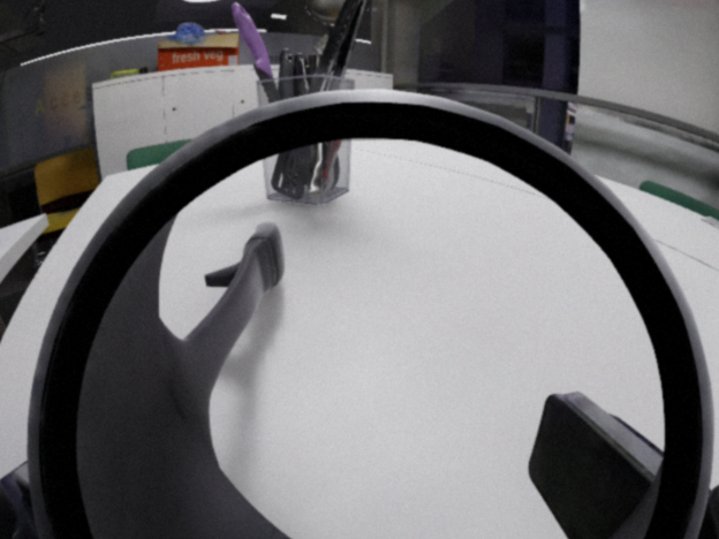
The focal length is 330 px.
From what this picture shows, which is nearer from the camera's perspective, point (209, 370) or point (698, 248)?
point (209, 370)

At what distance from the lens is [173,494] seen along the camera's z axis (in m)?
0.046

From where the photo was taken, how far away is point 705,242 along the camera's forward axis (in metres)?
0.384

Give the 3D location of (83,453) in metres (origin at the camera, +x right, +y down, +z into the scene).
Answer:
(-0.034, 0.023, 0.025)

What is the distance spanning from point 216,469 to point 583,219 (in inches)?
3.28

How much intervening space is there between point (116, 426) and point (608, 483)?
7.6cm

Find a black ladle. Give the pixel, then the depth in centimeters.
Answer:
(128,446), 4.0 centimeters

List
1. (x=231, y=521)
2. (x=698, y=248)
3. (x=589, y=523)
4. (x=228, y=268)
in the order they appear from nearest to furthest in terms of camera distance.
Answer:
1. (x=589, y=523)
2. (x=231, y=521)
3. (x=228, y=268)
4. (x=698, y=248)

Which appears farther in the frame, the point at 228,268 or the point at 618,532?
the point at 228,268

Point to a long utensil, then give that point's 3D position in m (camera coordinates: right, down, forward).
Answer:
[349, 10], at (-0.012, -0.298, 0.293)

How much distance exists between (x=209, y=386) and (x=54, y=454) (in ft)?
0.238

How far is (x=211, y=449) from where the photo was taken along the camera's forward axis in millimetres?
66

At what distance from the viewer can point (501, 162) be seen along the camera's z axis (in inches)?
0.64

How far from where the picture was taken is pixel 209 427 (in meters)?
0.068

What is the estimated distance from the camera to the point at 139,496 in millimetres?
37

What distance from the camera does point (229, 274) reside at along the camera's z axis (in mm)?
149

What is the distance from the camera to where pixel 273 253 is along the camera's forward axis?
0.179m

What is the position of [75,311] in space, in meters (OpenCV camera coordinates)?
(-0.016, 0.002, 0.013)

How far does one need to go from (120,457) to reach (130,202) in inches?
1.88
